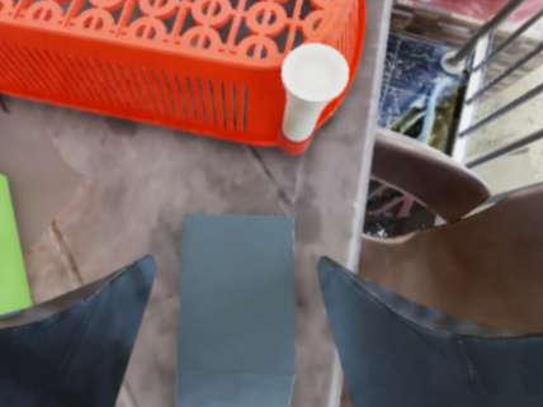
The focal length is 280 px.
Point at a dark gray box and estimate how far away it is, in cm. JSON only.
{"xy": [250, 294], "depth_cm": 14.6}
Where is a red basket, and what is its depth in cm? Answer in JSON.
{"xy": [308, 96], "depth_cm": 12.9}
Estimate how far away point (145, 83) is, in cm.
18.4
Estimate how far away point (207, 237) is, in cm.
15.6
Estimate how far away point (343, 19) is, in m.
0.167
